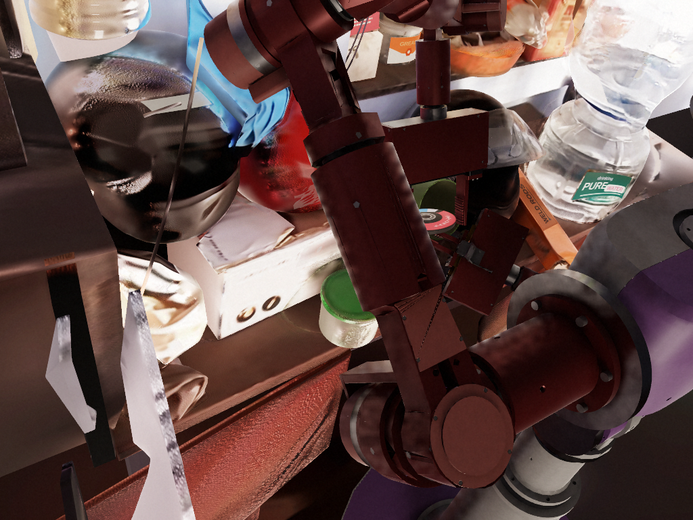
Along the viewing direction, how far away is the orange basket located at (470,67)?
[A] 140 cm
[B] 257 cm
A

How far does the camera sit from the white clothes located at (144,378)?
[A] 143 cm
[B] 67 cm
B

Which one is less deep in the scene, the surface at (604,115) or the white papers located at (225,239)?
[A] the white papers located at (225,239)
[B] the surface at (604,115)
A

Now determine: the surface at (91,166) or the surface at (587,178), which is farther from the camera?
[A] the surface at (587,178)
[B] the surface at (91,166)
A

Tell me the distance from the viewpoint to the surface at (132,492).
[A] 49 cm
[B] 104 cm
B

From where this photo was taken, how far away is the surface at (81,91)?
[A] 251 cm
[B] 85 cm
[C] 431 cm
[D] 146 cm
B

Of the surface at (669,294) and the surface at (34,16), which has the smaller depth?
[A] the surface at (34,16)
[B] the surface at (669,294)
B

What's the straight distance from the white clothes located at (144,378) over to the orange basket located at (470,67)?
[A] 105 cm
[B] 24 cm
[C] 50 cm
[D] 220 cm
A

